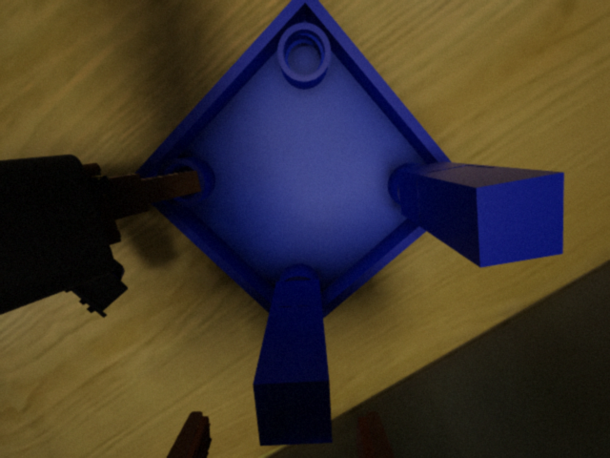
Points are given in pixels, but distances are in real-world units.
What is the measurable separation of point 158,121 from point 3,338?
9.05 inches

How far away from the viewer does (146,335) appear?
0.878 ft

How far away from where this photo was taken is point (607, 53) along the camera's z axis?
0.215 metres

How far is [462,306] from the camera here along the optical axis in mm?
260

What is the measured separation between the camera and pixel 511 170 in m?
0.129

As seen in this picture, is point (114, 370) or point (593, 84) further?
point (114, 370)

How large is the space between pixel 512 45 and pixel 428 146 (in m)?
0.095

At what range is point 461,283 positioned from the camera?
0.256 m

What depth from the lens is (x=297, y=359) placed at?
0.135 m

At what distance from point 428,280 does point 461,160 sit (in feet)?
0.310

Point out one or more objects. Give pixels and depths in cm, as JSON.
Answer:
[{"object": "blue table leg", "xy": [297, 359], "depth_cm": 13.5}]

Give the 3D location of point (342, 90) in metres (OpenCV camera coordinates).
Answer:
(0.026, -0.094, 0.216)

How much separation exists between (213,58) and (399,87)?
12.9cm

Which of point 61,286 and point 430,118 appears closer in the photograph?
point 61,286

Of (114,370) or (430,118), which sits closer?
(430,118)

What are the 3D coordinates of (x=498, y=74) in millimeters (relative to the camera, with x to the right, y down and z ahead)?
(132, -106, 218)

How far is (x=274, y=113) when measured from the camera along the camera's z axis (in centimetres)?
22.0

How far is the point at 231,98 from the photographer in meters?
0.216
